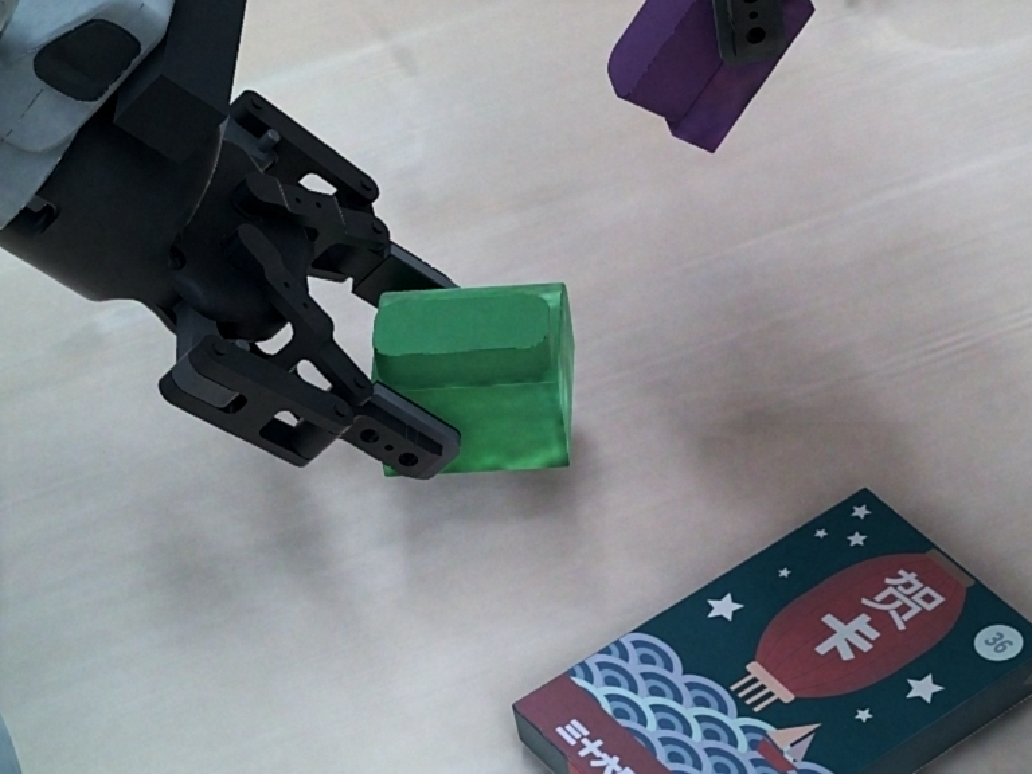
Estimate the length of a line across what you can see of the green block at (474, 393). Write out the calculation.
Real span ≈ 6.3 cm
Edge pixels: (468, 287), (479, 471)
Span in pixels = √((479 - 468)² + (471 - 287)²) = 184 px
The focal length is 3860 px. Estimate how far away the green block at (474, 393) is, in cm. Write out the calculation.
Distance from the camera = focal length · real span / span in pixels = 3860 · 6.3 / 184 = 132.2 cm
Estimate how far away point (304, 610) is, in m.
1.289
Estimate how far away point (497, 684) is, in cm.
125.7
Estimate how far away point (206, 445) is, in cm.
135.3
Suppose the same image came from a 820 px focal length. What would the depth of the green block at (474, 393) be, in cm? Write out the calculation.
Distance from the camera = focal length · real span / span in pixels = 820 · 6.3 / 184 = 28.1 cm
